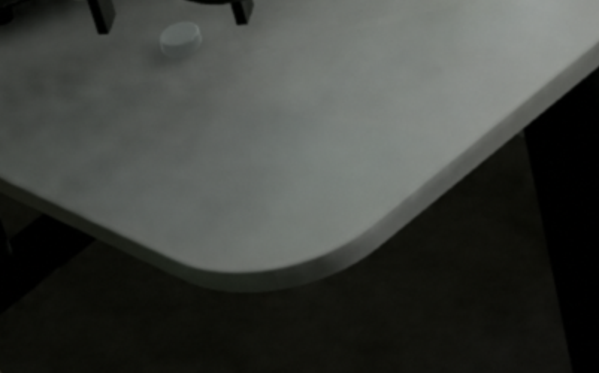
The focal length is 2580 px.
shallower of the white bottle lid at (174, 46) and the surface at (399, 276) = The white bottle lid at (174, 46)
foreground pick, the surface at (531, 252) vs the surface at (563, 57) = The surface at (563, 57)
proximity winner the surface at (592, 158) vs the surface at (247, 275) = The surface at (247, 275)
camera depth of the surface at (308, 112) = 1.55 meters
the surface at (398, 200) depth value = 1.46 meters
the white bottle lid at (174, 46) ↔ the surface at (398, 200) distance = 0.23 meters
